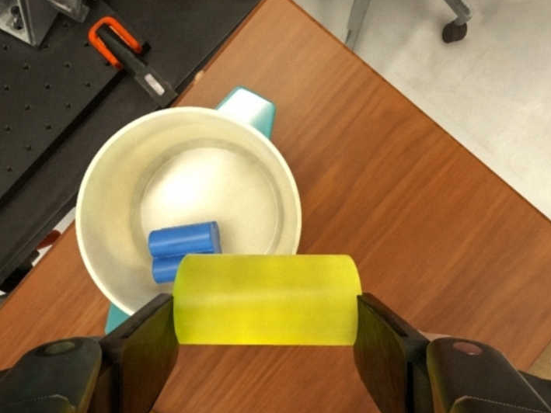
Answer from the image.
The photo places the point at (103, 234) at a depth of 174 millimeters.
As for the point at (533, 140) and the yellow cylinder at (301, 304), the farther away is the point at (533, 140).
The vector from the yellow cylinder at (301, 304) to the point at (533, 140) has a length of 1295 millimeters.
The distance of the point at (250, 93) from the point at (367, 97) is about 106 millimeters.
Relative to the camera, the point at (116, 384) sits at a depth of 55 millimeters.
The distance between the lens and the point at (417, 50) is 986 millimeters.
